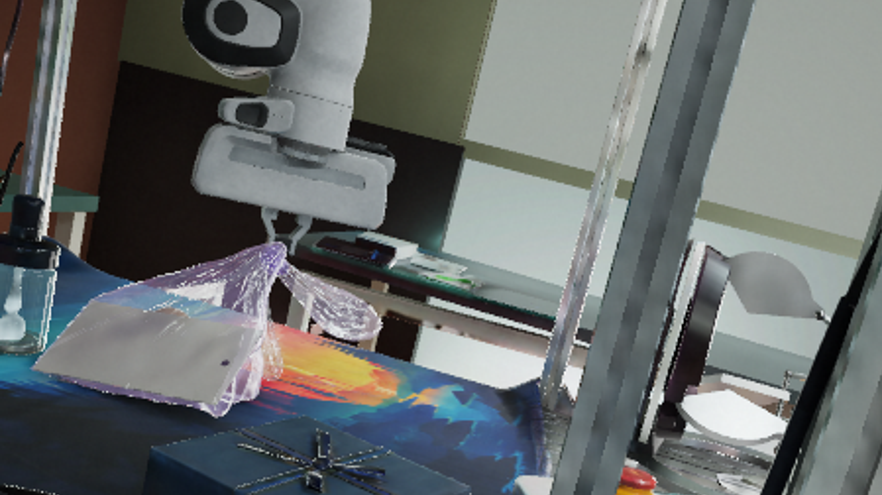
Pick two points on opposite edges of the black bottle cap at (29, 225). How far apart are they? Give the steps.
Physical span ≈ 7.1 cm
Opposite edges: (29, 194), (29, 268)
Span in the image = 268 - 194 = 74 px
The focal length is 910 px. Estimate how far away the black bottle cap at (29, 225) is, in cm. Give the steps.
Distance from the camera = focal length × physical span / span in the image = 910 × 7.1 / 74 = 87.3 cm
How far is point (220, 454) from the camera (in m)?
0.578
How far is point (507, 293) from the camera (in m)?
2.087
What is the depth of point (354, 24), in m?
0.914
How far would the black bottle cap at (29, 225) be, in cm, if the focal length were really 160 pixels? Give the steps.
Distance from the camera = focal length × physical span / span in the image = 160 × 7.1 / 74 = 15.4 cm
